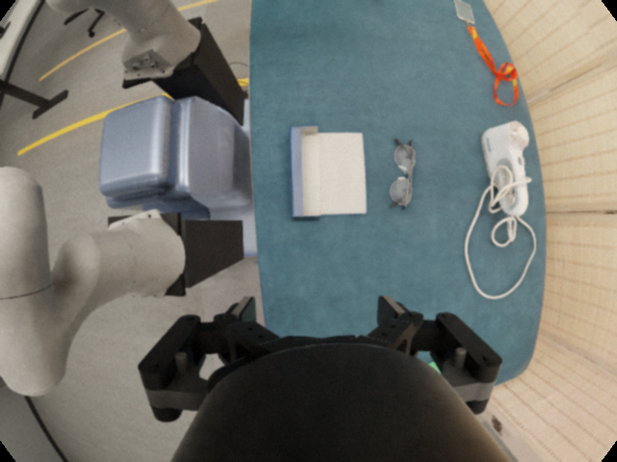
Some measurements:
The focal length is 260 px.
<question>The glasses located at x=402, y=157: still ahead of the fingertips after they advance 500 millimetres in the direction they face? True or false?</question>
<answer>false</answer>
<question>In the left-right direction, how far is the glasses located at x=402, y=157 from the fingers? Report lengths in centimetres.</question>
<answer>About 17.5 centimetres to the right, I think.</answer>
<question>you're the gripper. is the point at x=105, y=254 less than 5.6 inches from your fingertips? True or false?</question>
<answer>false</answer>
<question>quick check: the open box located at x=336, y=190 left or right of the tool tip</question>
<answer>From what I can see, right.</answer>
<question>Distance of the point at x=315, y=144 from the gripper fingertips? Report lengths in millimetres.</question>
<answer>That's about 356 millimetres.</answer>
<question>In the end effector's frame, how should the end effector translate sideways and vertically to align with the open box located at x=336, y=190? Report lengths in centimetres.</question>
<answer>You'd move 4.6 centimetres to the right and 11.3 centimetres up.</answer>
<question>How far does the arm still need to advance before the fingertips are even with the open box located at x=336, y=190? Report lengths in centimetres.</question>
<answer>Estimated 29.3 centimetres.</answer>
